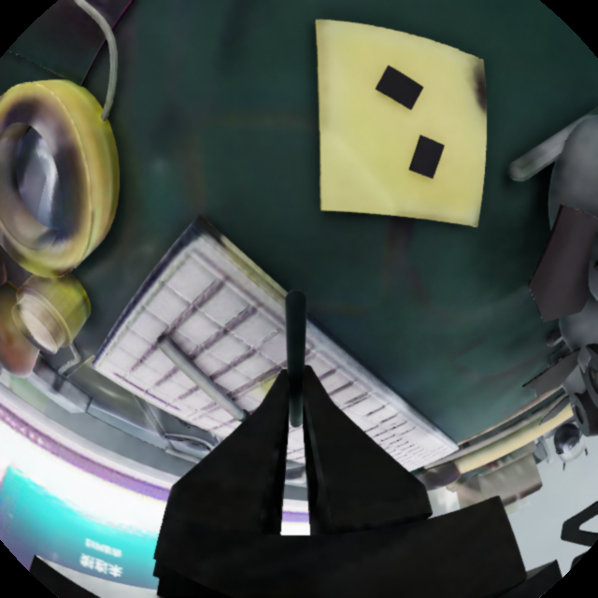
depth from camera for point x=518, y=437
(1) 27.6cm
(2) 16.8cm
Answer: 1
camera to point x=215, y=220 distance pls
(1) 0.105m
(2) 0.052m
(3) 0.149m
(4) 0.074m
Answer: 1
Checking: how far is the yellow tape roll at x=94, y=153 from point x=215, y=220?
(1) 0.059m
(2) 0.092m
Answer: 1
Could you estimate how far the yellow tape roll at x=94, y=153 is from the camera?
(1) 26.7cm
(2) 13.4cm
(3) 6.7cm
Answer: 3
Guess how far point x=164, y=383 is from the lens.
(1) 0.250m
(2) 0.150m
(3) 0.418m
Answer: 2
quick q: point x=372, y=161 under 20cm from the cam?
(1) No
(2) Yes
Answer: 2
